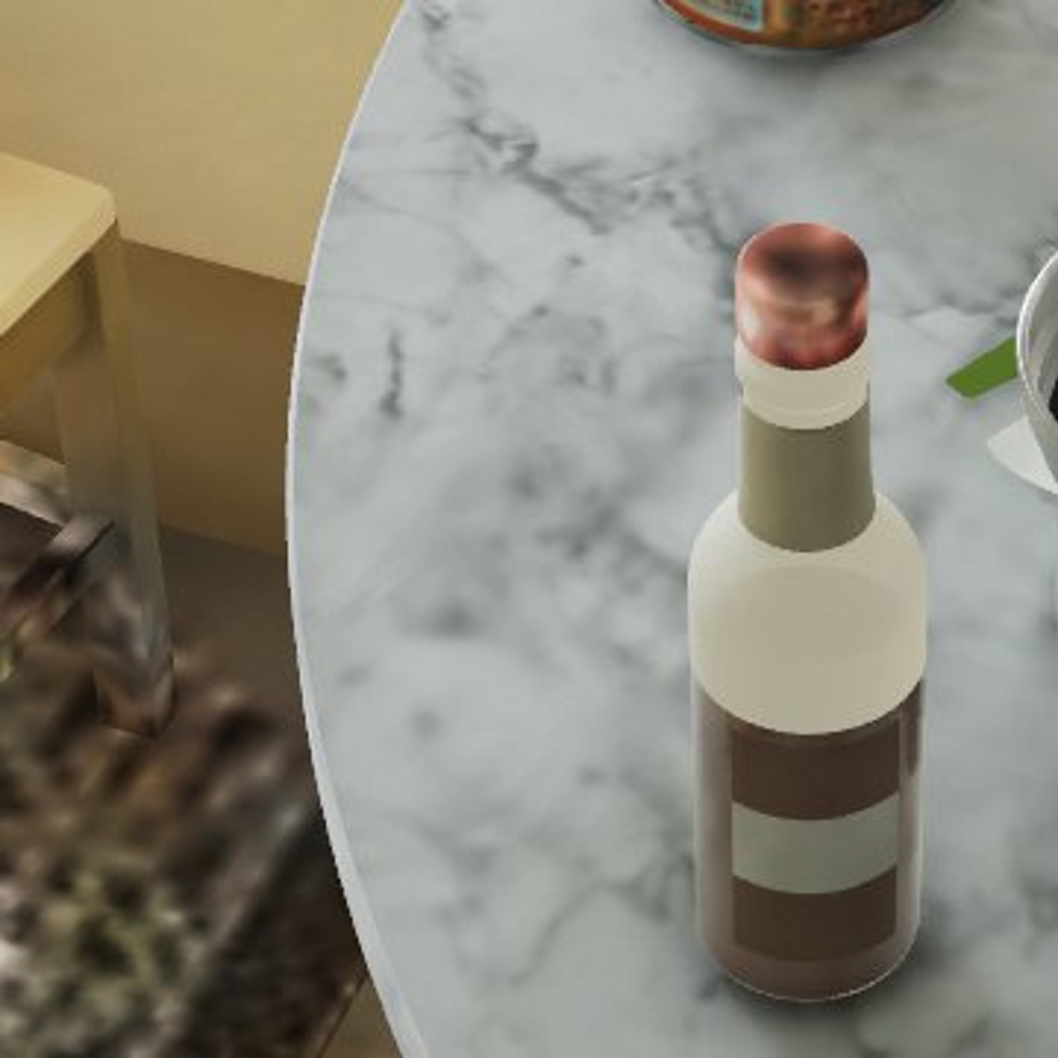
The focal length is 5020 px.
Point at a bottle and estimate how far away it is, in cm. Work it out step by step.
Location: (800, 615)
Endpoints: (691, 667), (925, 667)
Size in the image = 925 − 691 = 234 px
True size ≈ 4.4 cm
Depth = focal length × true size ÷ size in the image = 5020 × 4.4 ÷ 234 = 94.4 cm
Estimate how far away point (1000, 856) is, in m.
1.029
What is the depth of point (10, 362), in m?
1.866
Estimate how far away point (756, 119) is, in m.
1.197
